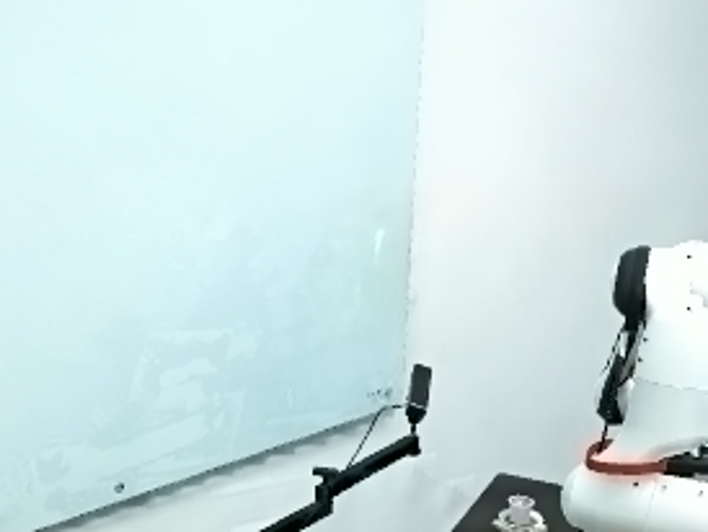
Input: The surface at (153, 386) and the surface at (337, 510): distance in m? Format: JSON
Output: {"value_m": 0.74}
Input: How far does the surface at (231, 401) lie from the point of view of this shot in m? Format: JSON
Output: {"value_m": 2.41}
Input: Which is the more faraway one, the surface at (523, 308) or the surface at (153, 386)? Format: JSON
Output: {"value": "surface at (523, 308)"}
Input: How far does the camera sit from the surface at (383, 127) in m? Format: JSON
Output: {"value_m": 2.57}
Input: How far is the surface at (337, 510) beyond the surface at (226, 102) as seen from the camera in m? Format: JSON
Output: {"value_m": 0.55}
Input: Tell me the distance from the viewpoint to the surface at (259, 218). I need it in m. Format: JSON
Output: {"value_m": 2.36}
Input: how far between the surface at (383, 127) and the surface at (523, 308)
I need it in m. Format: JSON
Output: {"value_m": 0.82}
